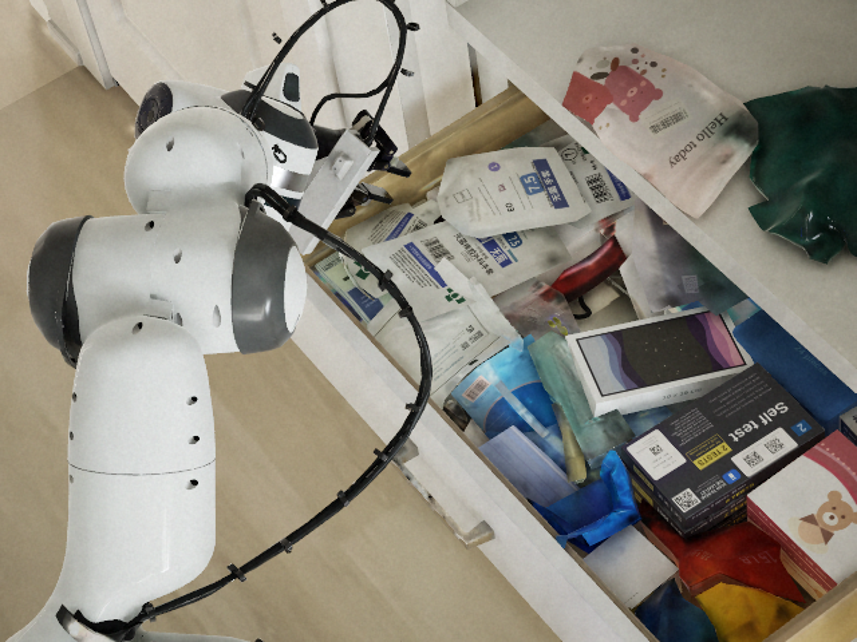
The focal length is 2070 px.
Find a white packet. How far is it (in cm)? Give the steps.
Location: (497, 207)
Endpoints: (438, 203), (572, 179)
Size in the image = sqrt((572 - 438)^2 + (203 - 179)^2) = 136 px
Physical size: about 15.6 cm
Distance from the camera = focal length * physical size / size in the image = 2070 * 15.6 / 136 = 237.4 cm
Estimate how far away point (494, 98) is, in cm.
238.1
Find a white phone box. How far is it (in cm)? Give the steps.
Location: (664, 371)
Endpoints: (579, 378), (739, 344)
Size in the image = sqrt((739 - 579)^2 + (378 - 344)^2) = 164 px
Physical size: about 17.6 cm
Distance from the camera = focal length * physical size / size in the image = 2070 * 17.6 / 164 = 222.1 cm
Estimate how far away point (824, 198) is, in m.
2.038
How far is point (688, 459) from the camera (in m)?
2.067
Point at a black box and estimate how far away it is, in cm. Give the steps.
Location: (766, 438)
Endpoints: (650, 490), (793, 398)
Size in the image = sqrt((793 - 650)^2 + (490 - 398)^2) = 170 px
Physical size: about 17.9 cm
Distance from the camera = focal length * physical size / size in the image = 2070 * 17.9 / 170 = 218.0 cm
